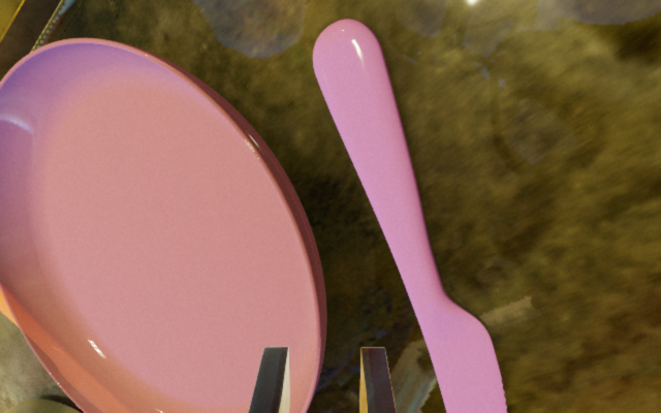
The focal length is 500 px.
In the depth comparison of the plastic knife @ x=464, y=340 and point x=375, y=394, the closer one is point x=375, y=394.
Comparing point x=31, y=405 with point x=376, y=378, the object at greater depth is point x=31, y=405.
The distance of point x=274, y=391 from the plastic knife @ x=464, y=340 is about 6.8 cm.
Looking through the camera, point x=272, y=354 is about 14.3 cm away.
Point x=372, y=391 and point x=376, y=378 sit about 0.5 cm from each other.
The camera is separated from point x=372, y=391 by 12.9 cm.
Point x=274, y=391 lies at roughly 12.9 cm from the camera.
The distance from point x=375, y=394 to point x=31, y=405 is 25.9 cm.
